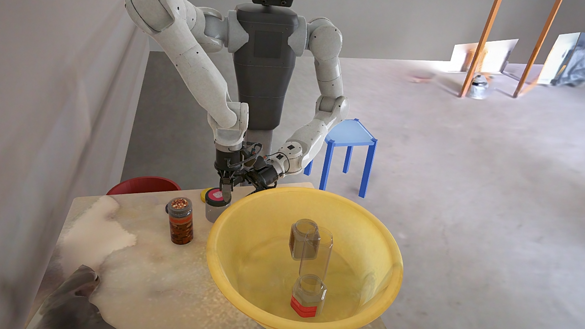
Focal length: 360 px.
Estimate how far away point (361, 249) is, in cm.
101.1
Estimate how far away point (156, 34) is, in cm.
85.2
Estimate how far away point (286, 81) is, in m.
1.24
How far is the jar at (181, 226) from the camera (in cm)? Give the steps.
Physical size ≈ 6.4 cm
Endpoints: (169, 228), (193, 226)
Size in the image = √((193 − 169)² + (228 − 226)²) = 24 px
Distance from the camera = focal length × physical size / size in the image = 360 × 6.4 / 24 = 96.0 cm
